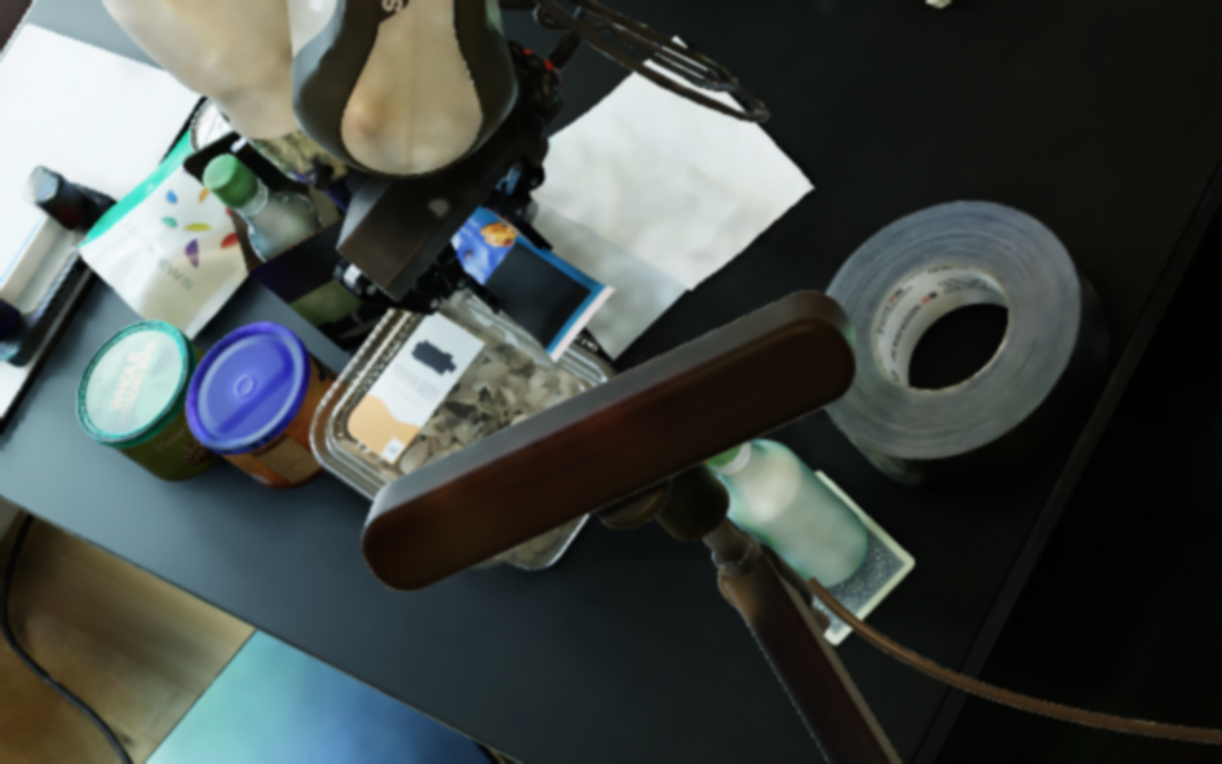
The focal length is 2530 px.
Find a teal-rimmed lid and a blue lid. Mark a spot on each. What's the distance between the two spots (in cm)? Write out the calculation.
Teal-rimmed lid: pixel (126, 390), depth ~ 160.3 cm
Blue lid: pixel (243, 413), depth ~ 154.9 cm
Difference across the image ~ 8.3 cm
Depth difference = 160.3 - 154.9 = 5.4 cm
Distance = sqrt(difference across the image**2 + depth difference**2) = sqrt(8.3**2 + 5.4**2) = 9.9 cm
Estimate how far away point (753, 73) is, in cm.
156.3
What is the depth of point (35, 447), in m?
1.712
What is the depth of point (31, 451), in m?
1.712
